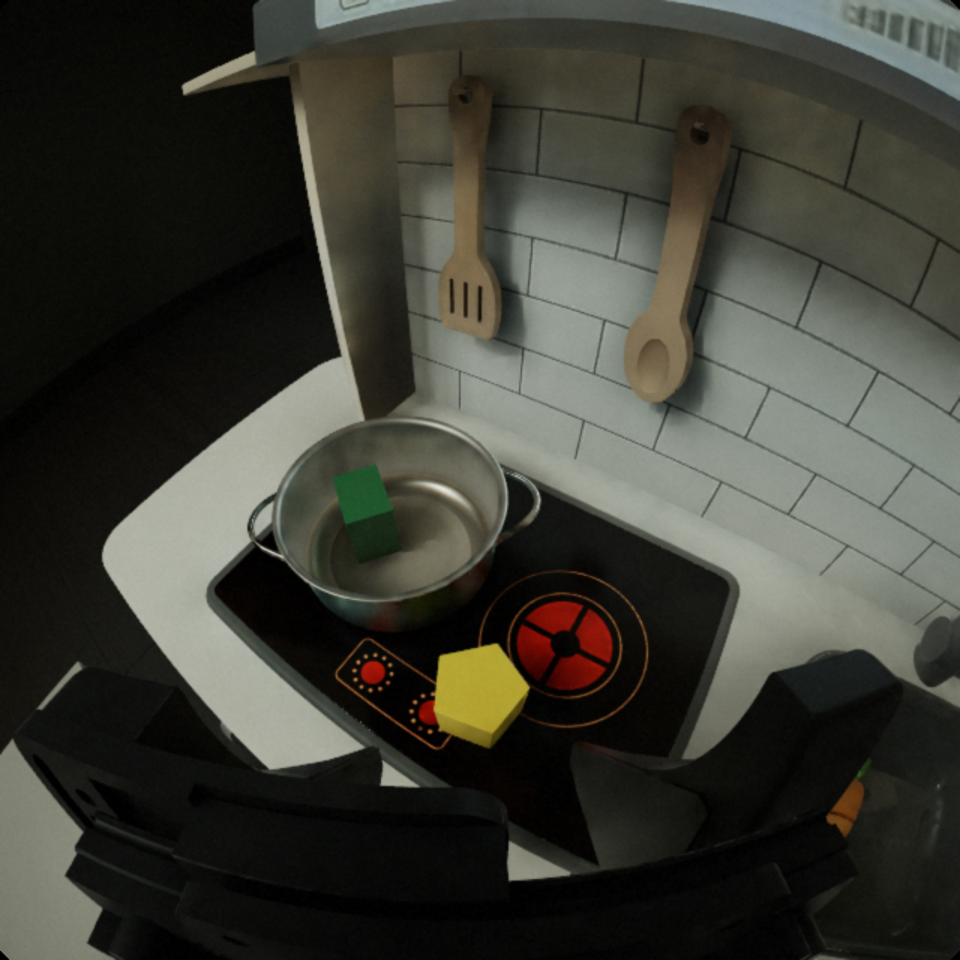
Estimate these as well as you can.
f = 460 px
Are my finger tips less than 0.08 m off from the silver pot at 459,485? (Y/N) N
Could you tell me how far to the left or right the yellow block at 483,683 is from the fingers (m)? Just the number. Count right as positive. +0.004
Figure out the three-component gripper-frame offset to the spot at pixel 602,338. I need it in m. Just the number. Positive means right and up and forward. (+0.076, +0.135, +0.157)
Should you shift left or right to be lined up with the green block at 359,516? left
Would the hand remain short of the green block at 359,516 following a 0.2 m forward move along its axis? (Y/N) N
Sideways adjustment for the wooden spoon at 657,347 (m)? Just the number. Use signs: + is right. +0.094
how far left right up down to get on the wooden slotted spatula at 458,302
I need it in m. Just the number. Positive means right and up. (-0.007, +0.155)
How distant is the spot at pixel 500,590 from the gripper fingertips (m)? Just the number. 0.119
